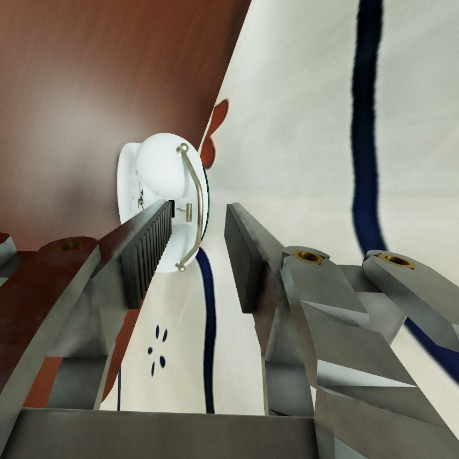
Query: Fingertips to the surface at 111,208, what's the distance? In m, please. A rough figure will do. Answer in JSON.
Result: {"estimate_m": 0.16}
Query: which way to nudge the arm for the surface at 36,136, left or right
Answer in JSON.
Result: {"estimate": "left"}
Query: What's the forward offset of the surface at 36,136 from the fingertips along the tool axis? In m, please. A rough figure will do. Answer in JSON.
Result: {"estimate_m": 0.10}
